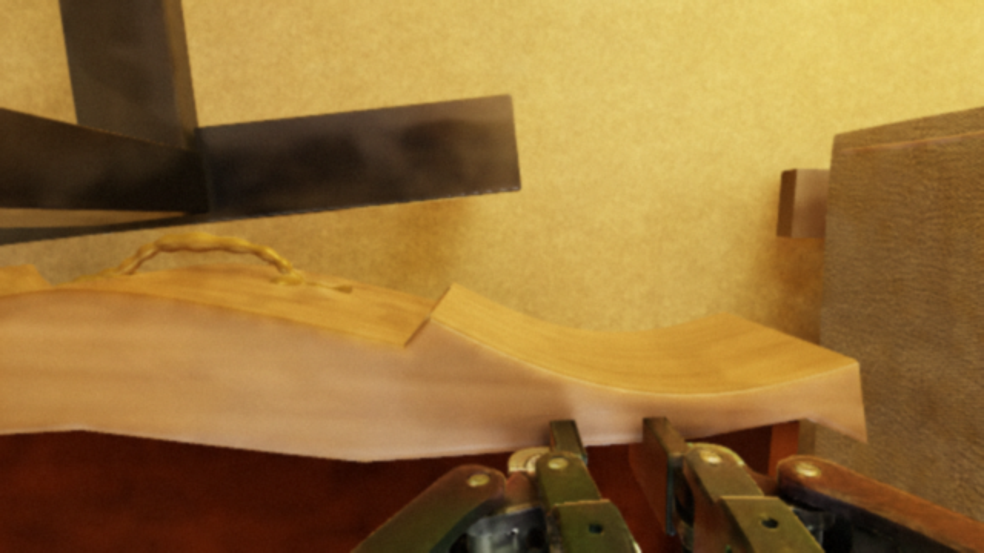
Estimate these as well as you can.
Before grasping, in my camera's picture, do I need to go up or down to point straight at point column 557, row 327? Return JSON.
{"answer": "up"}
Before grasping, in my camera's picture, do I need to go up or down to point straight at point column 458, row 312? Return JSON.
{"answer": "up"}
Fingertips to point column 563, row 260, what's the distance (meters)? Roughly is fine. Return JSON.
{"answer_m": 0.42}
From the tips of the fingers, how far forward along the approach axis is point column 557, row 327 (meters)? Roughly is fine. Return JSON.
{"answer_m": 0.06}
Compute the lateral displacement of point column 458, row 312 from the center of the fingertips. (Unit: meters) Roughly is fine. Return JSON. Use signs: + is right.
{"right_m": -0.04}
